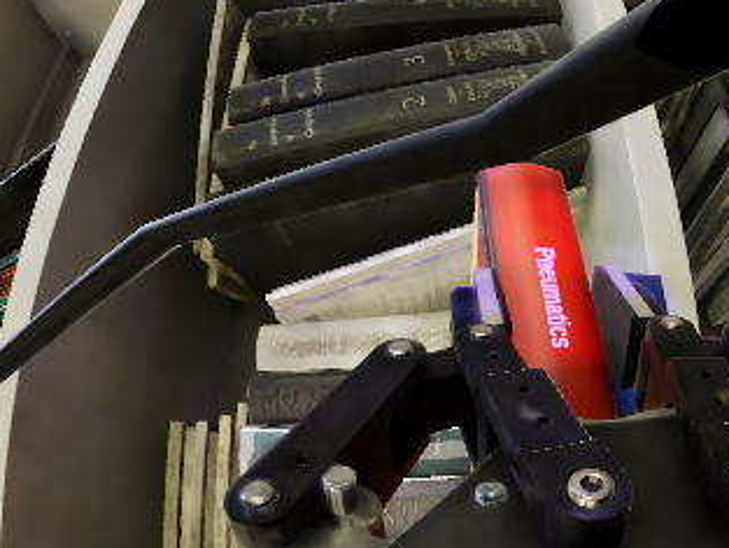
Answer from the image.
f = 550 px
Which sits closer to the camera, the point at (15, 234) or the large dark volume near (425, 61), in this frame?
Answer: The large dark volume near (425, 61) is closer to the camera.
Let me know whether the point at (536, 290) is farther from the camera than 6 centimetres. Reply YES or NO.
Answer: YES
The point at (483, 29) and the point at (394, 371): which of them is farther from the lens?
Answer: I'd go with the point at (483, 29).
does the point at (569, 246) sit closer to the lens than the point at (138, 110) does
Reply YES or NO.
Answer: YES
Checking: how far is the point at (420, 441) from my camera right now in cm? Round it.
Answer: That's 12 centimetres.
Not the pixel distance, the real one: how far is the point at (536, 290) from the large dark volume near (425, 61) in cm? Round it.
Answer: Just about 31 centimetres.
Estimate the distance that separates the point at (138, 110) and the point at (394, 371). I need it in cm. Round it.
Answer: 39 centimetres or so.
